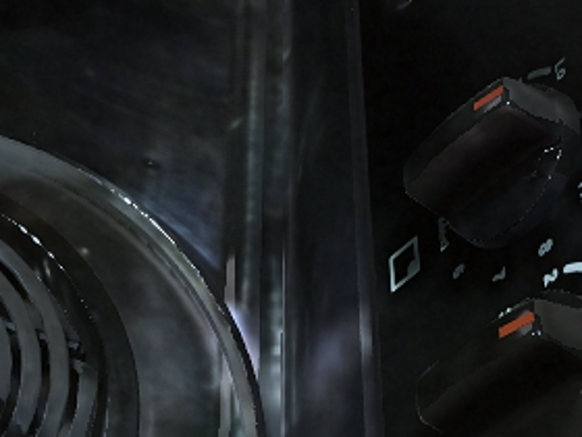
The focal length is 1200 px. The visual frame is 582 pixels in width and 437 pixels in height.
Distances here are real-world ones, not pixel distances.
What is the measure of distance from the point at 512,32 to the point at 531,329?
133 mm

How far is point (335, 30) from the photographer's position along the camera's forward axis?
23.67 inches

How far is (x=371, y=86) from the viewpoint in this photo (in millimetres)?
446

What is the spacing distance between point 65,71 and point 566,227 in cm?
37.2

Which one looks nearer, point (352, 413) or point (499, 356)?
point (499, 356)

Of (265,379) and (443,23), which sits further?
(265,379)

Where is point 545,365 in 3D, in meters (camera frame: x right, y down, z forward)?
(0.059, 0.034, 0.280)

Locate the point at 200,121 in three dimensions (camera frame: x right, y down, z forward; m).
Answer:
(-0.048, -0.052, 0.640)

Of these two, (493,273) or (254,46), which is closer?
(493,273)

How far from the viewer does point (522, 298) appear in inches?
12.79

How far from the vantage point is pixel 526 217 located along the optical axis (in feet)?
1.082

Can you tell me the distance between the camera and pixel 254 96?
0.653m

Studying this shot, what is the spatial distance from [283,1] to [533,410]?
0.456m

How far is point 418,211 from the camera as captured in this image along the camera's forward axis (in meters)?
0.386

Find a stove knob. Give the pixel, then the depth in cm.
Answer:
(485, 177), 34.1 cm

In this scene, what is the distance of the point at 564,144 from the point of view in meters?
0.327

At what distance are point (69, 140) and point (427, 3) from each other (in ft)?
0.768

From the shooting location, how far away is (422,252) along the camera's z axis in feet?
1.228
